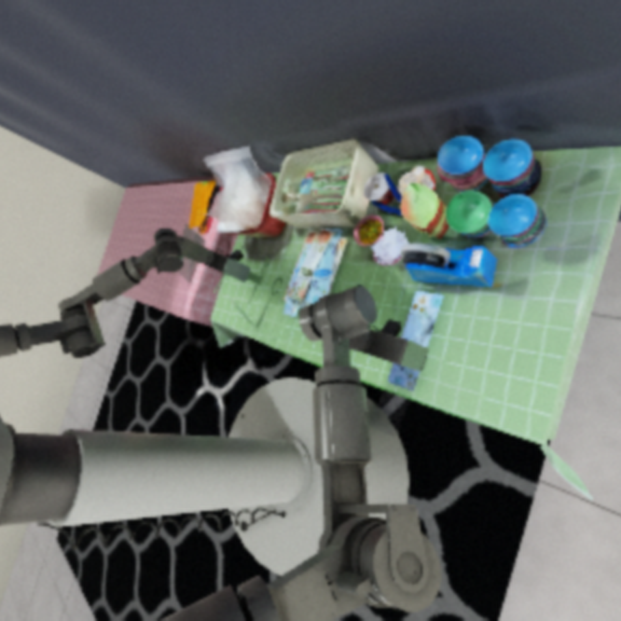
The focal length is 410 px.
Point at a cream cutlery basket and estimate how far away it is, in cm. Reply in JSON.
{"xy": [326, 158], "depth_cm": 111.4}
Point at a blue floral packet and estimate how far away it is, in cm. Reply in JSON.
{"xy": [393, 391], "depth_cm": 85.7}
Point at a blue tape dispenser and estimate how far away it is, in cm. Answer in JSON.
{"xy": [464, 261], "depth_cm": 78.2}
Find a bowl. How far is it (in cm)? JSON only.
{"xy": [462, 152], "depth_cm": 80.2}
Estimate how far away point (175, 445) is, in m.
0.833
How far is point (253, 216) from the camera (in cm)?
116.1
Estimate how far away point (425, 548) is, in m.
0.371
